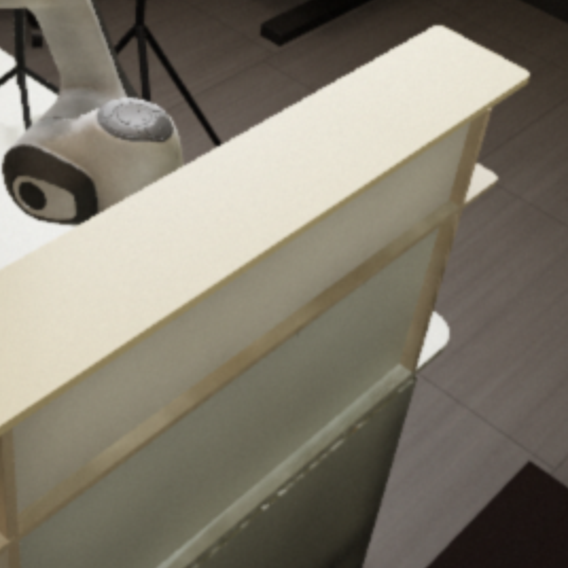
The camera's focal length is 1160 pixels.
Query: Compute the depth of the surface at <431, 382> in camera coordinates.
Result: 2.166 m
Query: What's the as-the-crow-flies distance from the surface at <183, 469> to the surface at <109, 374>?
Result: 0.240 m
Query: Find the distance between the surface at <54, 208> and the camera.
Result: 1.102 m
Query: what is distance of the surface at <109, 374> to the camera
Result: 0.891 m
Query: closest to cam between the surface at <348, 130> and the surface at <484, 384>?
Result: the surface at <348, 130>
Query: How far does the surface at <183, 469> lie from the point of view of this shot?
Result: 1.103 m
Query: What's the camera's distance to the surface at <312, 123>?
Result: 1.082 m
